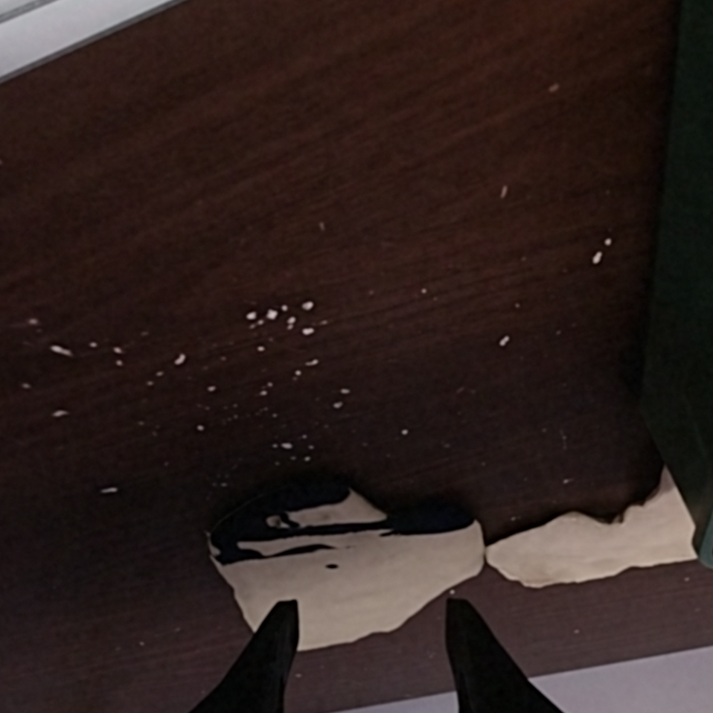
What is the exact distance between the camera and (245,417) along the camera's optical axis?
0.872 feet

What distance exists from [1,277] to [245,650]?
0.17 m

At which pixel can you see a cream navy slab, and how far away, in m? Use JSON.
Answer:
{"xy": [318, 565], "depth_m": 0.348}

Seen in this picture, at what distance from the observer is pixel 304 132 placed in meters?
0.18

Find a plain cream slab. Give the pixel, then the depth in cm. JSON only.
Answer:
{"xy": [604, 551], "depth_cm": 38.5}

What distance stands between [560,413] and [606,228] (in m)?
0.11

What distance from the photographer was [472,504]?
0.34 metres

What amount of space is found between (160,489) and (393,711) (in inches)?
20.39

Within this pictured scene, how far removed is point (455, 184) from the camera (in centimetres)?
19.2

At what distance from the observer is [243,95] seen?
16.9cm

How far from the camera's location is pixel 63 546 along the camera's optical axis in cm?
33.6

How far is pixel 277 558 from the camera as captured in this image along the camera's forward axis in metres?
0.34

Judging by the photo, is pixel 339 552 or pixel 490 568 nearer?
pixel 339 552

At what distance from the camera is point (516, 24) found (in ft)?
0.53

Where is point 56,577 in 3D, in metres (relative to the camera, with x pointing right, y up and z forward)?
(-0.201, -0.148, 0.362)

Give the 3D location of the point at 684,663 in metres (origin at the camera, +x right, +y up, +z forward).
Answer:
(0.369, -0.346, 0.592)

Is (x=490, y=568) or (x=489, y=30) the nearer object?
(x=489, y=30)

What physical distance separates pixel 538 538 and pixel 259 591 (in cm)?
19.3

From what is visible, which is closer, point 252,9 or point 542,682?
point 252,9
